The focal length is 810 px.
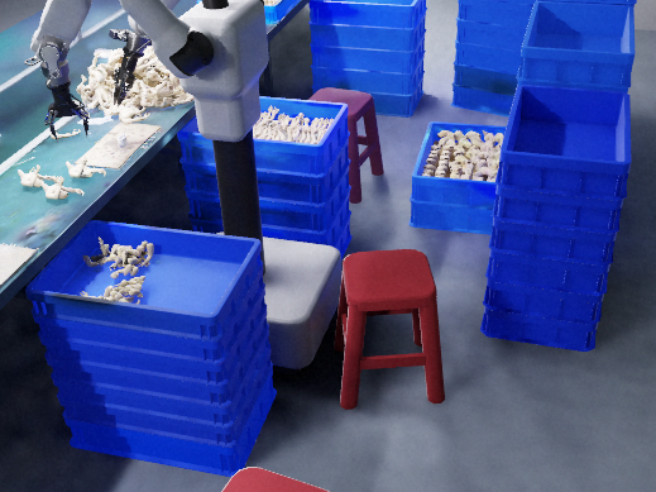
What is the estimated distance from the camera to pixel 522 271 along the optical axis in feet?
9.020

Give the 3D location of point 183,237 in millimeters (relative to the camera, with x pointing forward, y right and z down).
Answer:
(2439, -433, -26)

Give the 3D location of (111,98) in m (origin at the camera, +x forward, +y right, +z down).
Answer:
(2.986, -0.790, -0.540)

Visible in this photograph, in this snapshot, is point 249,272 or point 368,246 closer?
point 249,272

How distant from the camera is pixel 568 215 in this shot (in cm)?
259.2

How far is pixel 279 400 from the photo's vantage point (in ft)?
8.809

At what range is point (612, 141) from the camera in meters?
2.850

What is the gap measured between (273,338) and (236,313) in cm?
44.6

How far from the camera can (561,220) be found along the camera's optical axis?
260.8cm

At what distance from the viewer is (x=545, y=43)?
131.27 inches

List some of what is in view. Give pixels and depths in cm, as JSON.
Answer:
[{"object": "stacked crate", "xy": [191, 353], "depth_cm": 218.7}, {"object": "blue crate", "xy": [441, 189], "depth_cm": 344.3}]

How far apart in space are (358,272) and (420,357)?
0.334m

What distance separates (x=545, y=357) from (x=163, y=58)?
5.322ft

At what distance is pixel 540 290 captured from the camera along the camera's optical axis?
2.755m

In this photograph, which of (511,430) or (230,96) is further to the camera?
(511,430)

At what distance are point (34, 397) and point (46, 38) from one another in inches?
47.62

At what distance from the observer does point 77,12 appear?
2.143m

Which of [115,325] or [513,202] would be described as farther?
[513,202]
